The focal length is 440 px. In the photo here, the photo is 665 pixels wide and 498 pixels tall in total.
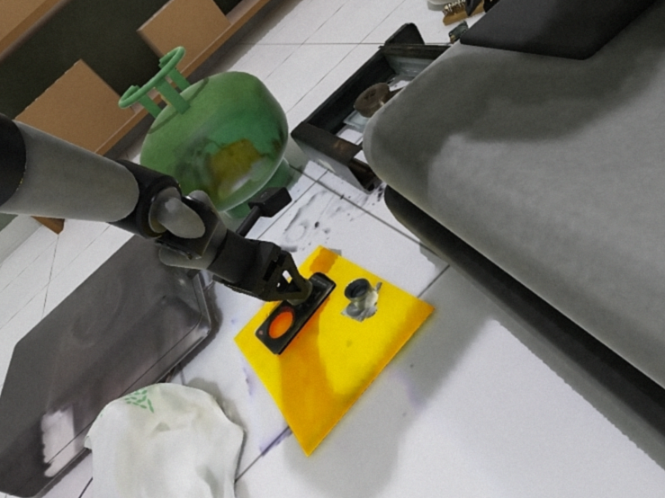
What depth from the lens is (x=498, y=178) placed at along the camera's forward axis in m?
0.28

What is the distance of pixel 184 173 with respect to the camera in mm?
780

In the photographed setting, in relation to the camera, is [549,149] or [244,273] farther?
[244,273]

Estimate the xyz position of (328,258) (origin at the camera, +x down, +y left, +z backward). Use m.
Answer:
(0.014, 0.007, -0.673)

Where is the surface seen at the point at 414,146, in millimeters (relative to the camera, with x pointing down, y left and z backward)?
(-84, -68, -363)

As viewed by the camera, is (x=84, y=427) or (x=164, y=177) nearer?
(x=164, y=177)

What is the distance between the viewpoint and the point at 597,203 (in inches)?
8.95

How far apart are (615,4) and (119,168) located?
39.6 centimetres

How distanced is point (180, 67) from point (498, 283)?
1.86m

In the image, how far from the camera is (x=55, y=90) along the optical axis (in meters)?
1.68

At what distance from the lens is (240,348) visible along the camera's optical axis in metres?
0.66

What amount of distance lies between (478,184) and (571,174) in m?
0.06

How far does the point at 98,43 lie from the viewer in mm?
1984

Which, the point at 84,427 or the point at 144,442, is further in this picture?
the point at 84,427

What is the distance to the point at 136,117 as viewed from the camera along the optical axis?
5.919 ft

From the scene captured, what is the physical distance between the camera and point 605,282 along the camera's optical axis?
0.21m

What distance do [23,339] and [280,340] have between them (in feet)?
2.15
